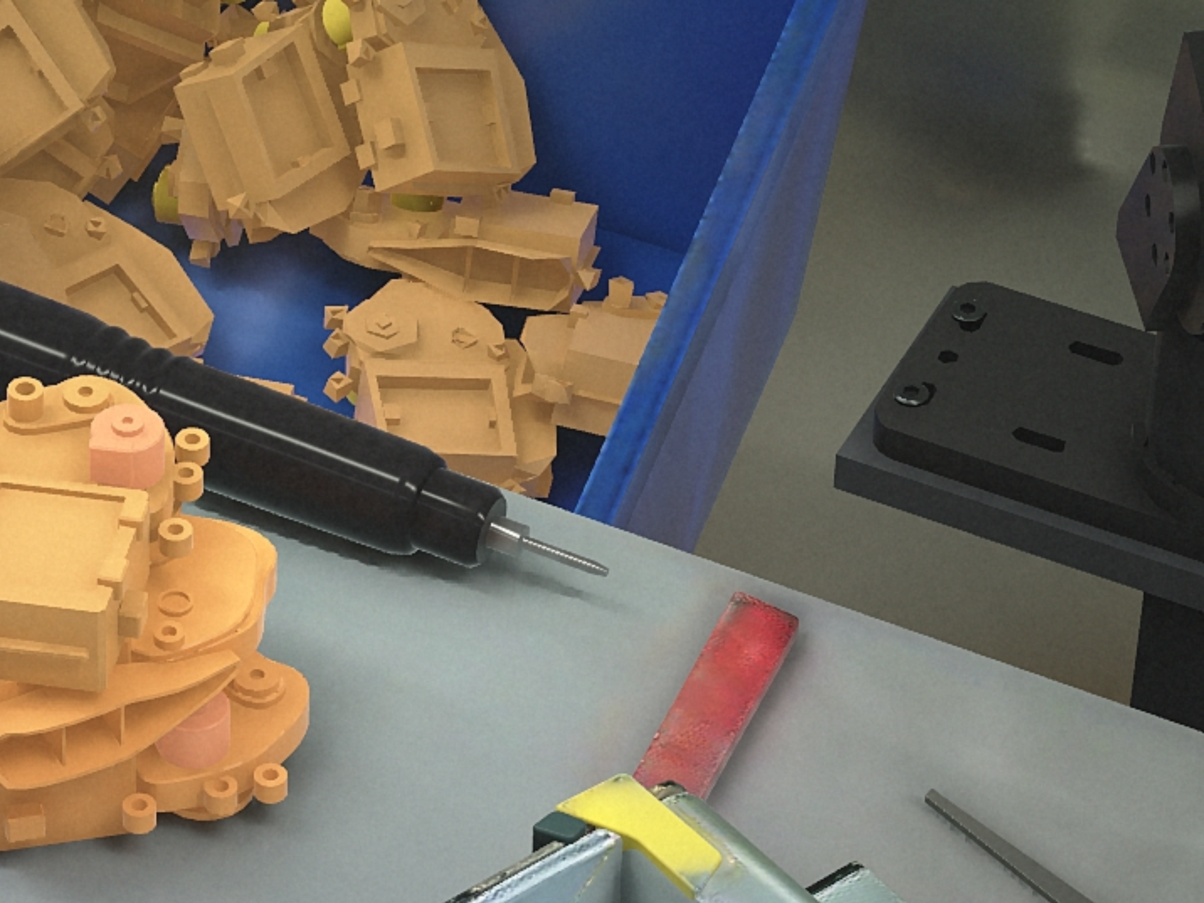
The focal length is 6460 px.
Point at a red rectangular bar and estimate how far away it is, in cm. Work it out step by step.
Location: (702, 745)
Opposite edges: (684, 682), (750, 719)
Apparent span = sqrt((750 - 684)**2 + (719 - 682)**2) = 76 px
Real span ~ 2.0 cm
Distance = focal length * real span / apparent span = 6460 * 2.0 / 76 = 170.0 cm
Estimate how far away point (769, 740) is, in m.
1.660
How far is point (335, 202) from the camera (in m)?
2.191
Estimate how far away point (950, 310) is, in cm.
176.3
